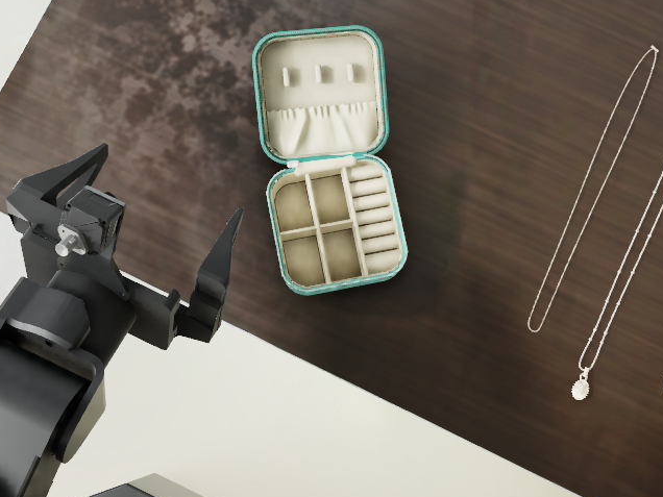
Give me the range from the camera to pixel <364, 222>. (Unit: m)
around 0.692 m
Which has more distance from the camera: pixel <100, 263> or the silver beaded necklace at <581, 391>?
the silver beaded necklace at <581, 391>
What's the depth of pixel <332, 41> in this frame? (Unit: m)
around 0.691 m
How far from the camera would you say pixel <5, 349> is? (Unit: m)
around 0.533 m
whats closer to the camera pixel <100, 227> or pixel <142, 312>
pixel <100, 227>
